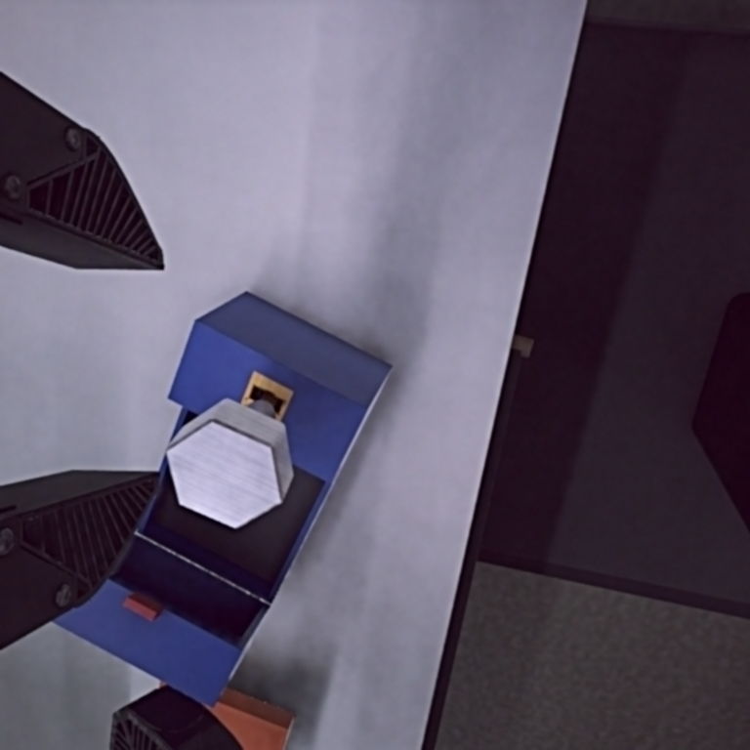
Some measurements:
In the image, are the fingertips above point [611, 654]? Yes.
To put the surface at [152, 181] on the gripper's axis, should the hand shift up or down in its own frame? Up.
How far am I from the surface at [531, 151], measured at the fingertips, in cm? 17.6 cm.
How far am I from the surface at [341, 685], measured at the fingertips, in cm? 25.6 cm.
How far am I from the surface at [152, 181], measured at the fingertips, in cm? 14.3 cm.
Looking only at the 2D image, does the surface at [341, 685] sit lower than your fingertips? Yes.
